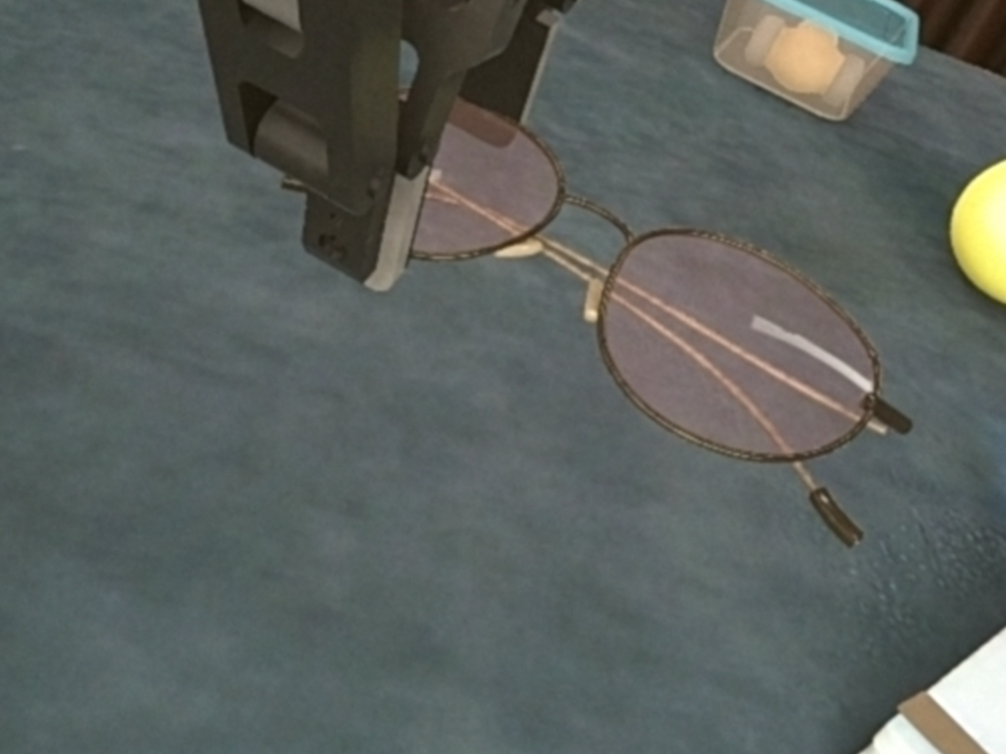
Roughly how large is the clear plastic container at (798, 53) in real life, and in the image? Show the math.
Actual span ≈ 10.0 cm
Opposite edges: (721, 22), (869, 93)
Apparent span = √((869 - 721)² + (93 - 22)²) = 164 px
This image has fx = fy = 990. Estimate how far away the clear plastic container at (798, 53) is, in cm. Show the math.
Depth = focal length · actual span / apparent span = 990 · 10.0 / 164 = 60.4 cm
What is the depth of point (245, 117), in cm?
14.9
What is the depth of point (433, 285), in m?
0.32
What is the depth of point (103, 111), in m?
0.33
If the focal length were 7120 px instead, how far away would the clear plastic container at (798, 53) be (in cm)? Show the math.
Depth = focal length · actual span / apparent span = 7120 · 10.0 / 164 = 434.1 cm
